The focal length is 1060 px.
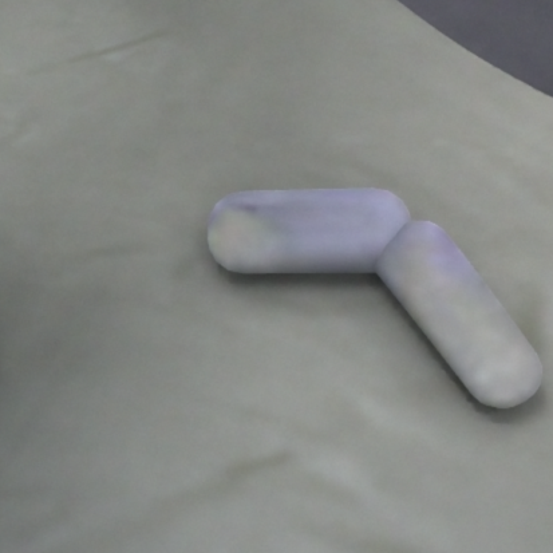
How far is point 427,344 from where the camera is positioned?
51.4 cm

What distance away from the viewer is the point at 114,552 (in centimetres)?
43.1

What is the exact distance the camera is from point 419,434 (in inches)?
18.73

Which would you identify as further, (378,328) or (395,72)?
(395,72)

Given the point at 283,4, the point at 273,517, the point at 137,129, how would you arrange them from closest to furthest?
1. the point at 273,517
2. the point at 137,129
3. the point at 283,4

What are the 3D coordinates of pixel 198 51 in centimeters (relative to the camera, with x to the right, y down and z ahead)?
(-5.2, -15.1, 70.0)

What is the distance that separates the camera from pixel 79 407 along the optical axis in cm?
48.3

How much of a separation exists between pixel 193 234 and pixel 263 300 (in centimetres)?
6.2

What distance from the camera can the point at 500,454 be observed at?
469 millimetres

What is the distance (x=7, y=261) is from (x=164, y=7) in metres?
0.272

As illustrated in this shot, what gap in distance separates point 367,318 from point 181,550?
0.154 metres

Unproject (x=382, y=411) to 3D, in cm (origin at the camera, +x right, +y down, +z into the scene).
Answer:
(4.7, 6.0, 48.4)

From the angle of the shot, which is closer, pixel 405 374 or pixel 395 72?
pixel 405 374

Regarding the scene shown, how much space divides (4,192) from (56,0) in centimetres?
21.8

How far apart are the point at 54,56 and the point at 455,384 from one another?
0.362m

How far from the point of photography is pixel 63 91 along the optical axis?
66.6cm

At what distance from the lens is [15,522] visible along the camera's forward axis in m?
0.440

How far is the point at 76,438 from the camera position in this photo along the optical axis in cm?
47.1

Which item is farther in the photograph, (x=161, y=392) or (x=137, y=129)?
(x=137, y=129)

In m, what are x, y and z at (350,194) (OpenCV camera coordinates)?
(0.037, -0.041, 0.534)

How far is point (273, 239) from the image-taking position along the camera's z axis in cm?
52.0

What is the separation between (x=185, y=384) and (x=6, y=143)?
0.725 feet

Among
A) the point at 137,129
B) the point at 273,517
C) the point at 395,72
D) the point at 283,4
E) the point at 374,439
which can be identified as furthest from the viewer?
the point at 283,4
